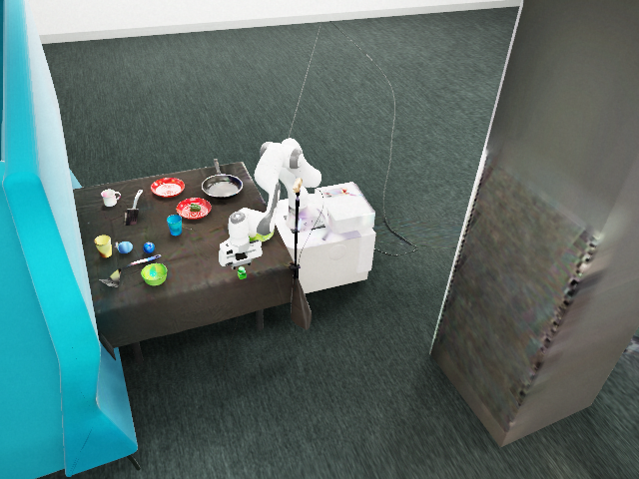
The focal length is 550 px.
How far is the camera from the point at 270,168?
2519 mm

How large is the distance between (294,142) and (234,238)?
624 mm

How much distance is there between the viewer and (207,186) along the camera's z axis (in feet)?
10.42

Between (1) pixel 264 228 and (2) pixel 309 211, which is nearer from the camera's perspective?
(1) pixel 264 228

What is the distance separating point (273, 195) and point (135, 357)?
3.829ft

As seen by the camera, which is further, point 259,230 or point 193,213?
point 193,213

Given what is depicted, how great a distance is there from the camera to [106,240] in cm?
269.5

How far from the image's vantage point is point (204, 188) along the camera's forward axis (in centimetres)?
314.0

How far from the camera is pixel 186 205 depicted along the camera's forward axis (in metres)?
3.04

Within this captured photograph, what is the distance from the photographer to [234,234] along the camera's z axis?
2401 millimetres

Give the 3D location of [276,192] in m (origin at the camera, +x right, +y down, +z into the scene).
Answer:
(-0.198, -0.216, 2.494)

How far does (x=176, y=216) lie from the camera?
2.83 meters

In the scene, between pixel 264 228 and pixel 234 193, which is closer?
pixel 264 228

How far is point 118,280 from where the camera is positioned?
2556mm

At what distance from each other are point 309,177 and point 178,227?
72.9 centimetres

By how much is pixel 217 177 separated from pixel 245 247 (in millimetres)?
904

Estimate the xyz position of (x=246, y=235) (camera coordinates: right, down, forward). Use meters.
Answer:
(-0.326, -0.020, 2.426)
